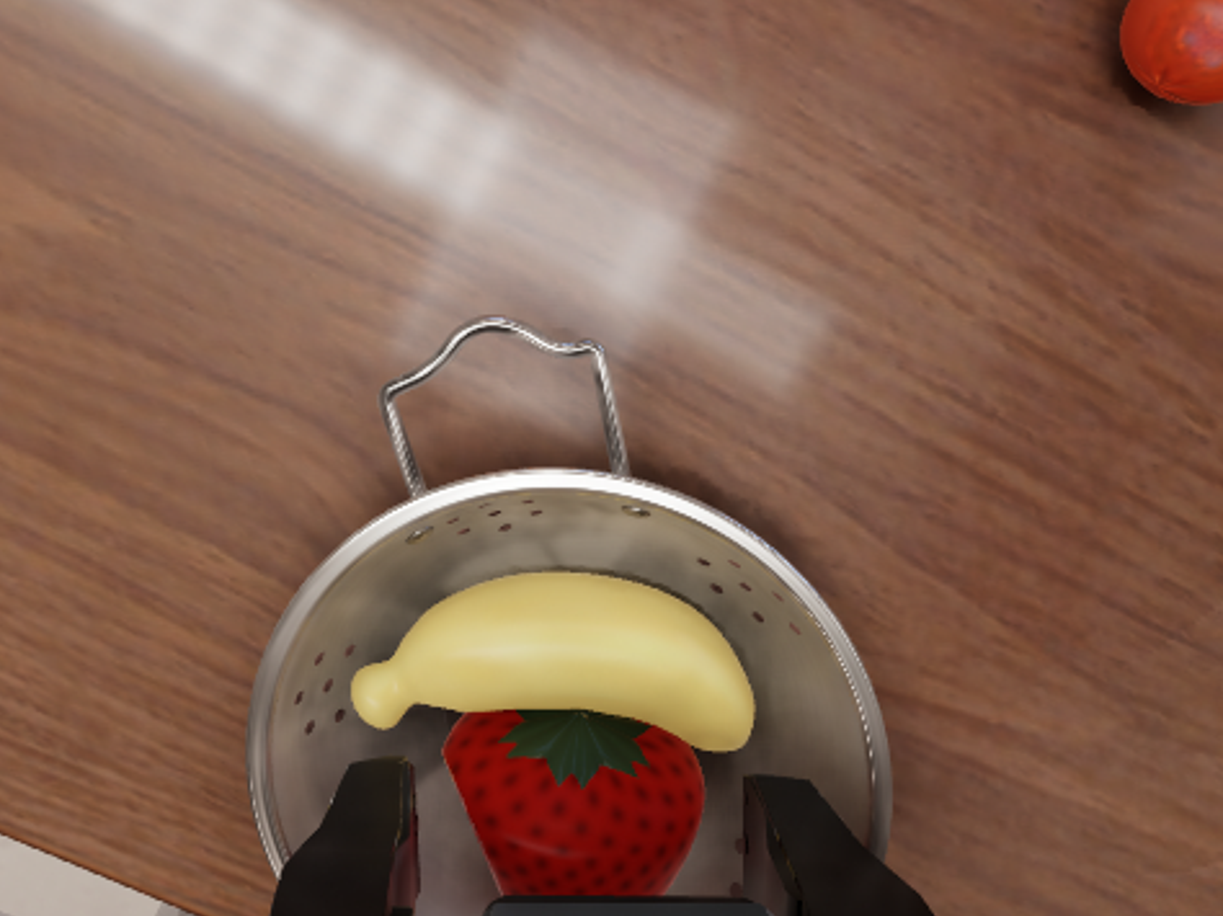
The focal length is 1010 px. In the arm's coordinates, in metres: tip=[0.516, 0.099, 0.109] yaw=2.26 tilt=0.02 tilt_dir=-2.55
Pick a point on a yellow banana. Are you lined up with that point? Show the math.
Yellow banana: pixel (504, 643)
Going straight down, the gripper lands at: (569, 730)
Error right in the picture ≈ -0.013 m
Error up in the picture ≈ 0.027 m
Picture right, in the arm's axes = (cos(yaw), sin(yaw)) = (cos(2.26), sin(2.26)) = (-0.636, 0.772)
Picture up, in the arm's axes = (-sin(yaw), cos(yaw)) = (-0.772, -0.636)
Move = error right × picture right + error up × picture up = -0.013 × (-0.636, 0.772) + 0.027 × (-0.772, -0.636) = (-0.013, -0.027) m
Target = tip + move = (0.516, 0.099) + (-0.013, -0.027) = (0.503, 0.072) m
Length of the move = √((-0.013)² + (-0.027)²) = 0.030 m
Lined up (within 0.02 m)? 0.030 ≥ 0.02, so no
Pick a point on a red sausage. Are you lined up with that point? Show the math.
Red sausage: pixel (1195, 6)
Going straight down, the gripper lands at: (569, 730)
Error right in the picture ≈ 0.099 m
Error up in the picture ≈ 0.131 m
Picture right, in the arm's axes = (cos(yaw), sin(yaw)) = (cos(2.26), sin(2.26)) = (-0.636, 0.772)
Picture up, in the arm's axes = (-sin(yaw), cos(yaw)) = (-0.772, -0.636)
Move = error right × picture right + error up × picture up = 0.099 × (-0.636, 0.772) + 0.131 × (-0.772, -0.636) = (-0.164, -0.007) m
Target = tip + move = (0.516, 0.099) + (-0.164, -0.007) = (0.352, 0.092) m
Length of the move = √((-0.164)² + (-0.007)²) = 0.164 m
Lined up (within 0.02 m)? 0.164 ≥ 0.02, so no
